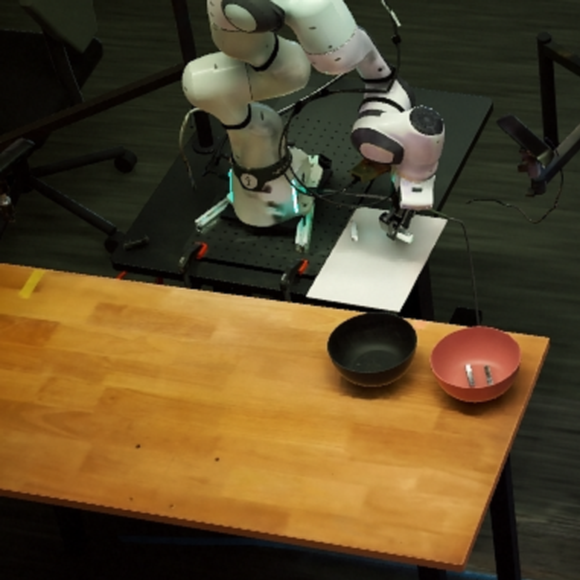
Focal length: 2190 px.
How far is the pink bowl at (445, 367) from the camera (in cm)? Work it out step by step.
True size ~ 16.6 cm
Edge pixels: (431, 364), (520, 364)
Size in pixels = 520 - 431 = 89 px
Depth = focal length * true size / size in pixels = 2190 * 16.6 / 89 = 408.5 cm
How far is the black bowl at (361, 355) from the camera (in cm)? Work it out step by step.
True size ~ 16.7 cm
Edge pixels: (327, 349), (415, 349)
Size in pixels = 415 - 327 = 88 px
Depth = focal length * true size / size in pixels = 2190 * 16.7 / 88 = 415.6 cm
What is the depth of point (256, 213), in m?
4.509
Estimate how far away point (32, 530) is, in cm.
496.6
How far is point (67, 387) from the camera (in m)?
4.216
